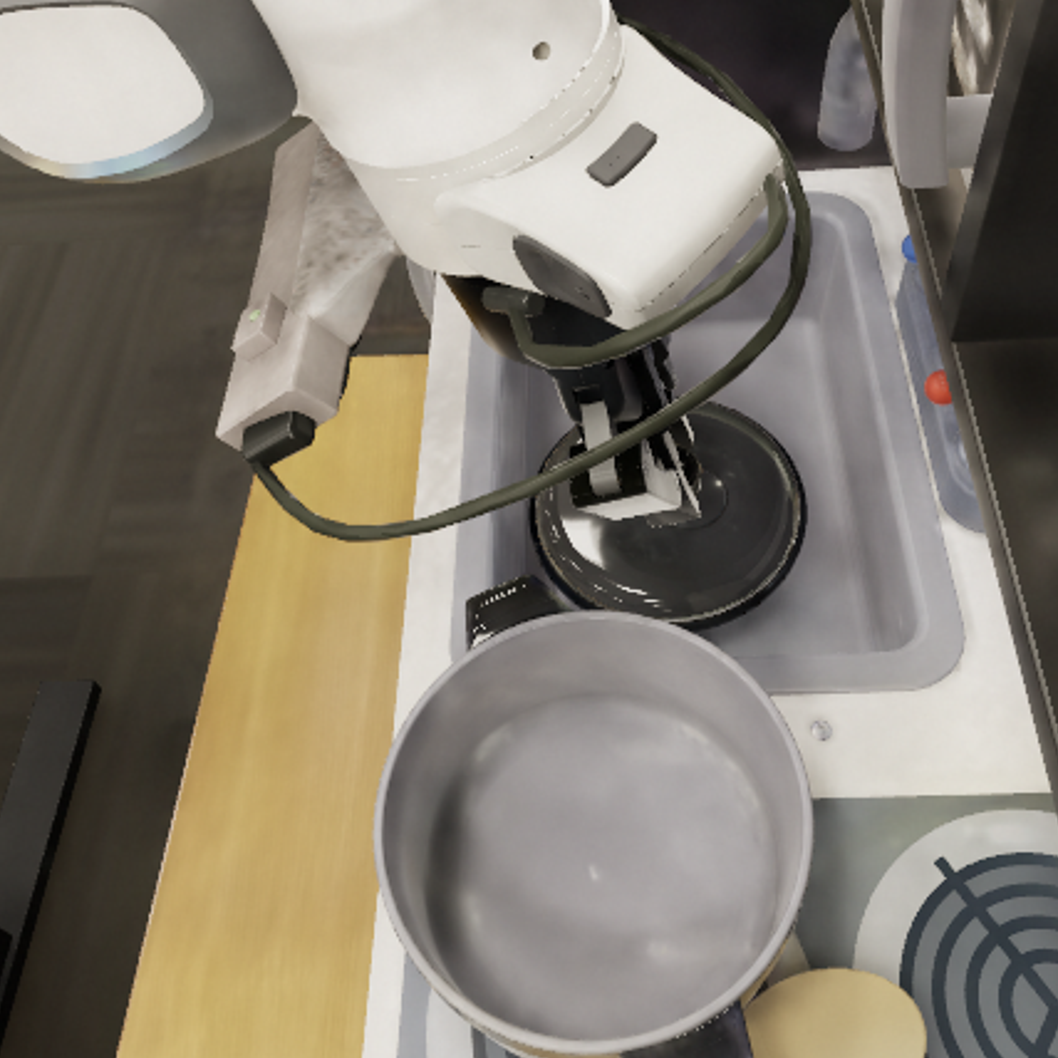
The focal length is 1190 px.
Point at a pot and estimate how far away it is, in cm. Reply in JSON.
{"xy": [583, 937], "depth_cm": 36.8}
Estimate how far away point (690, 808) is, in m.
0.390
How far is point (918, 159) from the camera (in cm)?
22.3
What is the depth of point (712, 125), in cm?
31.6
